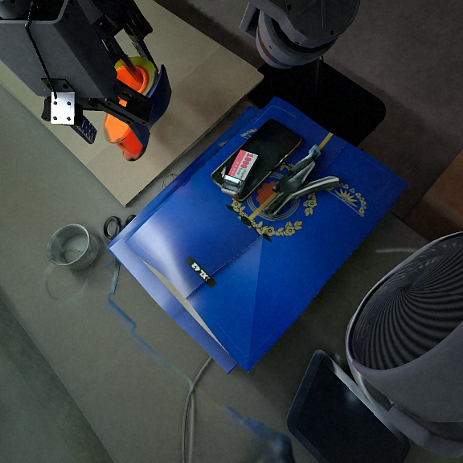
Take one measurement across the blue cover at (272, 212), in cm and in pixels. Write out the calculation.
Real size ~ 38.8 cm
Endpoints: (185, 308), (341, 138)
Size in the image = sqrt((341 - 185)**2 + (308 - 138)**2) = 231 px
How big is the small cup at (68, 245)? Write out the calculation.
Real size ~ 8.1 cm
Endpoints: (55, 232), (88, 265)
Size in the image = sqrt((88 - 55)**2 + (265 - 232)**2) = 47 px
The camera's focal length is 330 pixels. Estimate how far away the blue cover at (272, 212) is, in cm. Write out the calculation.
Distance from the camera = focal length * real size / size in the image = 330 * 38.8 / 231 = 55.4 cm
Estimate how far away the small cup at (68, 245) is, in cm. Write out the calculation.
Distance from the camera = focal length * real size / size in the image = 330 * 8.1 / 47 = 56.9 cm
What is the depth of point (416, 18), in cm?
165.7
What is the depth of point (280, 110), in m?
0.61
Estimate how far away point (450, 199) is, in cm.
96.6
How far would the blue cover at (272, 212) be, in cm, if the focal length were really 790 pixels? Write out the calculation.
Distance from the camera = focal length * real size / size in the image = 790 * 38.8 / 231 = 132.7 cm
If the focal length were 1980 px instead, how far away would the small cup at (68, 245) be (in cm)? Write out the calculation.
Distance from the camera = focal length * real size / size in the image = 1980 * 8.1 / 47 = 341.2 cm
